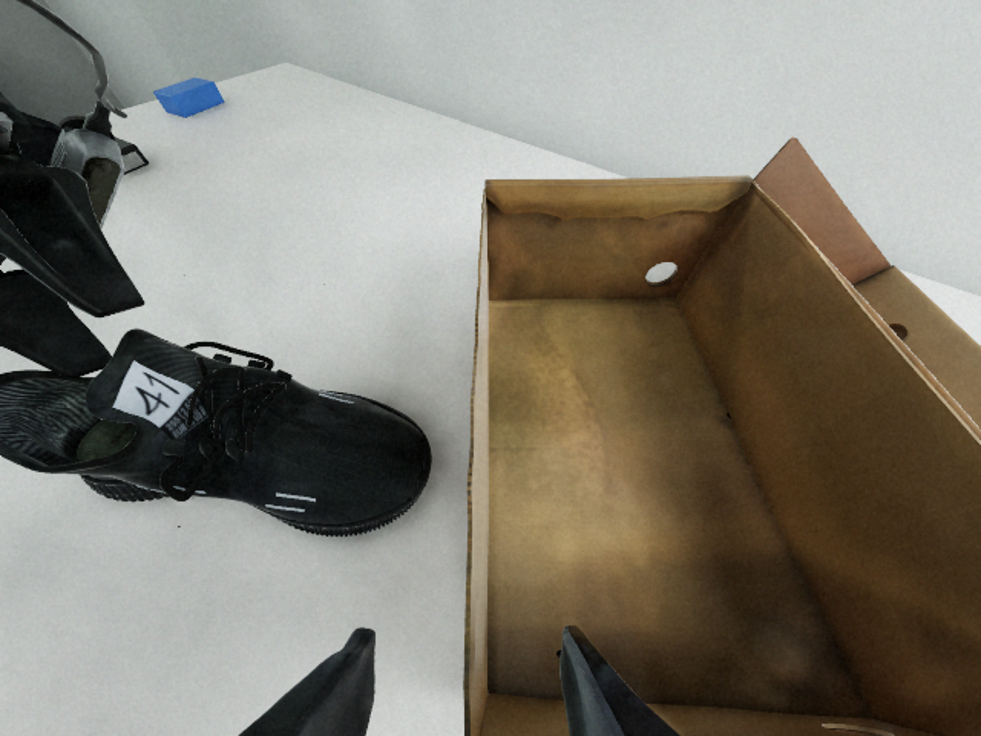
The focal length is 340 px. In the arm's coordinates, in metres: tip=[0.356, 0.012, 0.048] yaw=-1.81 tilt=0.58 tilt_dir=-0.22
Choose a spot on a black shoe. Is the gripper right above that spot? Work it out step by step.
Black shoe: at (121, 433)
Where the gripper would land: (470, 654)
Error right in the picture ≈ -0.265 m
Error up in the picture ≈ 0.117 m
Picture right, in the arm's axes = (cos(yaw), sin(yaw)) = (cos(-1.81), sin(-1.81)) = (-0.237, -0.972)
Picture up, in the arm's axes = (-sin(yaw), cos(yaw)) = (0.972, -0.237)
Move = error right * picture right + error up * picture up = -0.265 * (-0.237, -0.972) + 0.117 * (0.972, -0.237) = (0.177, 0.230) m
Goal = tip + move = (0.356, 0.012) + (0.177, 0.230) = (0.533, 0.242) m
Length of the move = sqrt(0.177^2 + 0.230^2) = 0.290 m
Lined up (within 0.02 m)? 0.290 >= 0.02, so no
